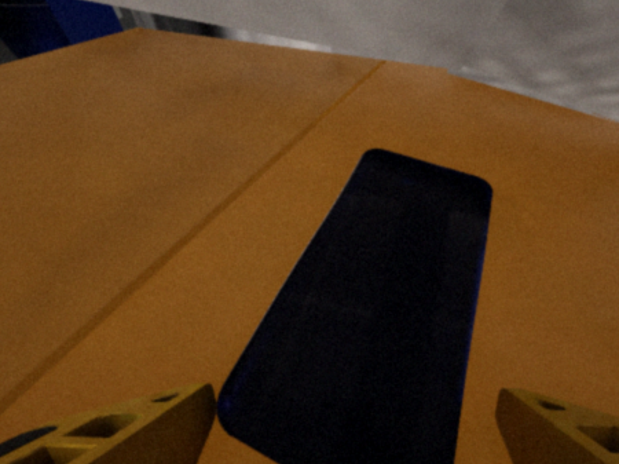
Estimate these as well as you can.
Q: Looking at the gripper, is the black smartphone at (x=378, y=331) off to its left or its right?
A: right
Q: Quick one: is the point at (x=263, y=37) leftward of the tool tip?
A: yes
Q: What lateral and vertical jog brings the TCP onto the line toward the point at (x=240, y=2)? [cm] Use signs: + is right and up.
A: [-8.6, +18.7]
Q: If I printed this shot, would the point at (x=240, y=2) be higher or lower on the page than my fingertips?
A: higher
